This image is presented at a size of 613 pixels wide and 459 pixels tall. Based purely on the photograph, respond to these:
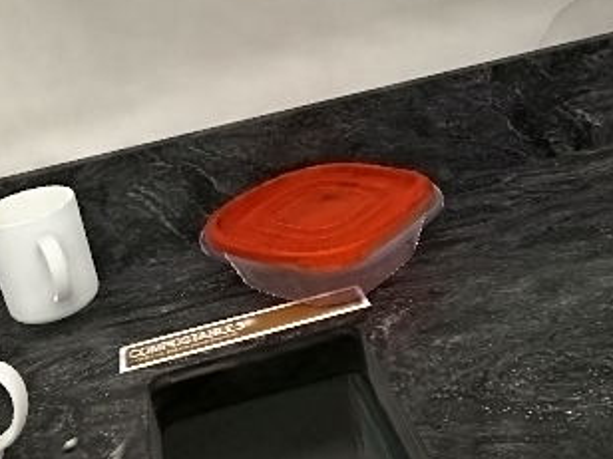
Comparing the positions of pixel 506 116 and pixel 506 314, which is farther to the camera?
pixel 506 116

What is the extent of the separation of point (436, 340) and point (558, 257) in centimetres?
12.9

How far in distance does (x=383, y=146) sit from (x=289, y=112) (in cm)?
9.1

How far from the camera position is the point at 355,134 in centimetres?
69.9

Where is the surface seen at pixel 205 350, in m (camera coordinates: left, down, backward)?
(0.070, 0.082, -0.555)

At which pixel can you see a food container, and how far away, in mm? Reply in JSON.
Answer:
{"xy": [317, 285], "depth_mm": 561}

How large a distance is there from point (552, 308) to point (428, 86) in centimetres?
24.9

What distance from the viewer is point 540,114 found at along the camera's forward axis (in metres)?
0.730

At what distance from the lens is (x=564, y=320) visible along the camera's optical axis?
51.5 centimetres

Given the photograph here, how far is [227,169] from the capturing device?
0.686 meters

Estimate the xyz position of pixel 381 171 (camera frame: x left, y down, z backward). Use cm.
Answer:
(-6.1, -4.9, -65.8)

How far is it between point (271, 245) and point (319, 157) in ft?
0.489

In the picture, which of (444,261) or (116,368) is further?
(444,261)

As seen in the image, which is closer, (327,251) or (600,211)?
(327,251)

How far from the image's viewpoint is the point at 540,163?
0.742 metres

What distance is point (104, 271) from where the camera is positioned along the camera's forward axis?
0.698 meters

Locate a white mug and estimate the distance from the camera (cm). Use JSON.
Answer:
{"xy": [42, 255], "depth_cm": 60.1}

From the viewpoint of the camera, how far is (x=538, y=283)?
55.9 centimetres

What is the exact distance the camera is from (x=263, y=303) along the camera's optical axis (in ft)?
1.969
